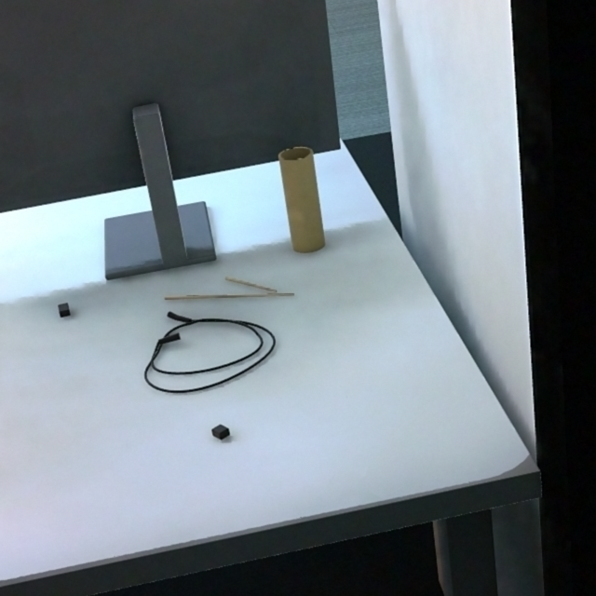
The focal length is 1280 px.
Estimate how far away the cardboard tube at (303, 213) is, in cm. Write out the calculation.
Actual size ≈ 14.2 cm
Opposite edges: (294, 147), (309, 252)
Apparent size = sqrt((309 - 294)^2 + (252 - 147)^2) = 106 px
Distance from the camera = focal length * actual size / apparent size = 1280 * 14.2 / 106 = 171.5 cm
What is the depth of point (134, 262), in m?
1.751
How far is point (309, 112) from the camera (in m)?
1.755
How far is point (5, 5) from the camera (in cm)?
160.4
